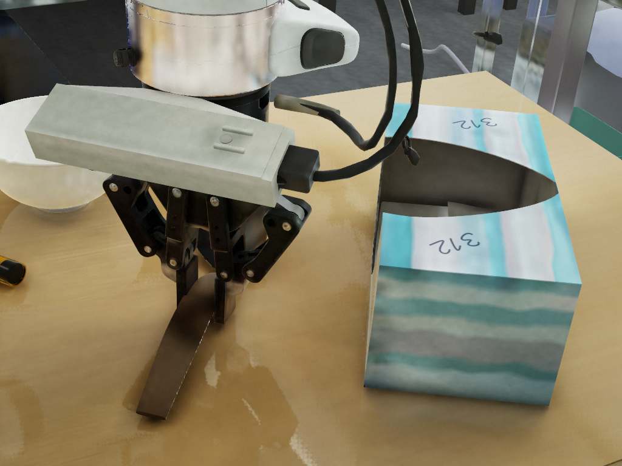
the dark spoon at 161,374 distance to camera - 54.6 centimetres
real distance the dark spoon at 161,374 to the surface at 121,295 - 10.3 centimetres
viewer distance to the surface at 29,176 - 65.6 centimetres
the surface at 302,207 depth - 55.3 centimetres
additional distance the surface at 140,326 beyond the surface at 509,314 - 8.1 centimetres
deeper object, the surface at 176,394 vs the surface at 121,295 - the surface at 121,295
